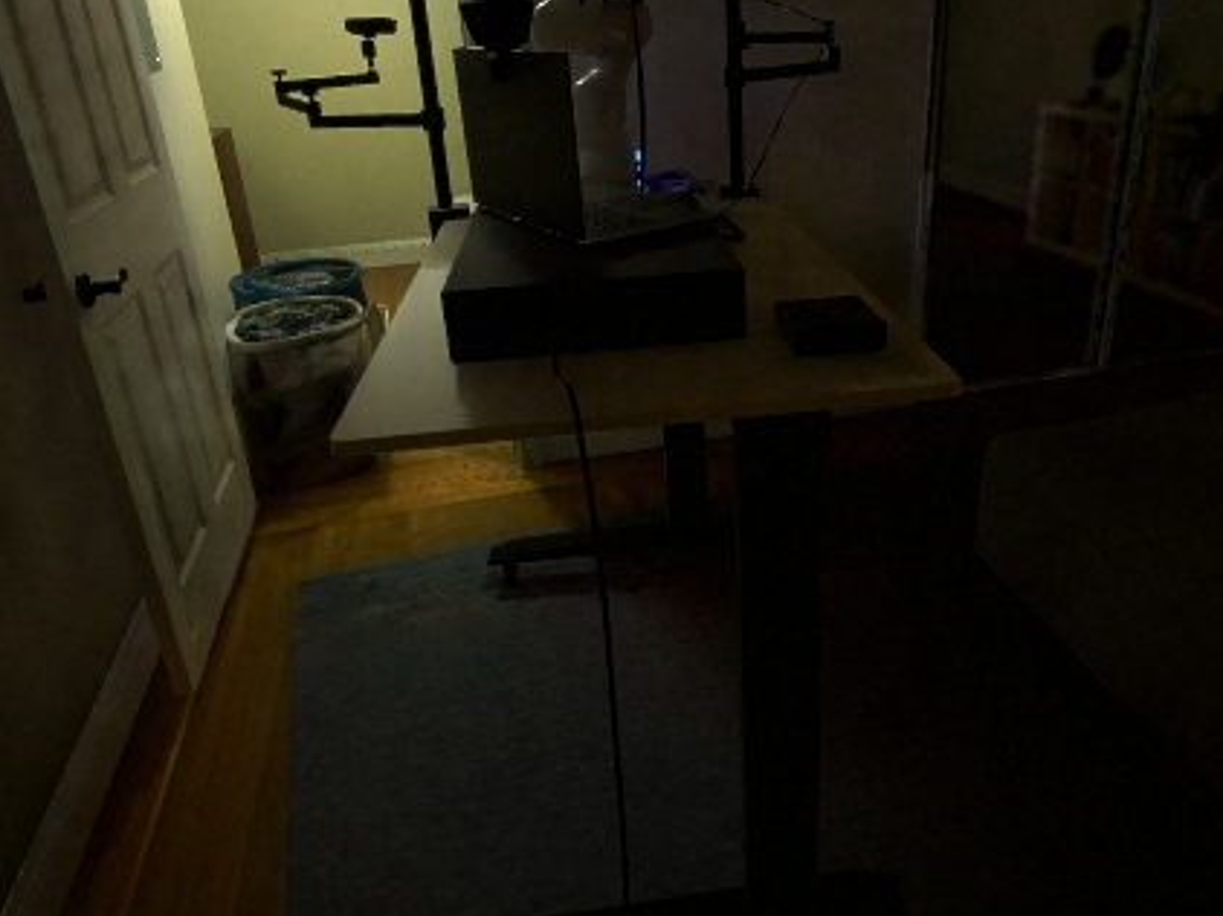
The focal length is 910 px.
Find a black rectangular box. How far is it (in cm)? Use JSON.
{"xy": [630, 288], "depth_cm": 106.1}
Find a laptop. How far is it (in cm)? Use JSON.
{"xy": [514, 146], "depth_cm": 122.6}
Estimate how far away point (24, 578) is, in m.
1.55
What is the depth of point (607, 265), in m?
1.11
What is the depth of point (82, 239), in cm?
166.5
